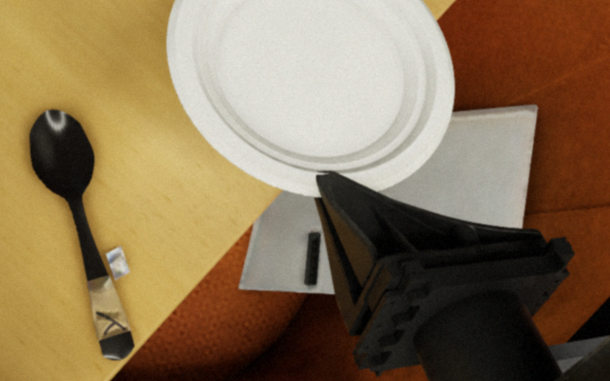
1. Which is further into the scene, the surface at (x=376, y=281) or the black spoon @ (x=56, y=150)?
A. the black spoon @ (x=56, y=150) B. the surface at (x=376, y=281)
A.
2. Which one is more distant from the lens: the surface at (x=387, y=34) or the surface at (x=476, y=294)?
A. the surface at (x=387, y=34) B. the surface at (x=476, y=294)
A.
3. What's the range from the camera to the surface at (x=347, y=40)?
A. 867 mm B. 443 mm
B.
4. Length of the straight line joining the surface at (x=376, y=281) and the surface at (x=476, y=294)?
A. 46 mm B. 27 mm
A.
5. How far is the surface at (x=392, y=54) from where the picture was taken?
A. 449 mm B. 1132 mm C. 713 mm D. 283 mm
A.
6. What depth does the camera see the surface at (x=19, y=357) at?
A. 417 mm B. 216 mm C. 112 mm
A.
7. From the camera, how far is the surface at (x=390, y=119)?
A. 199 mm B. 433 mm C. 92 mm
B.
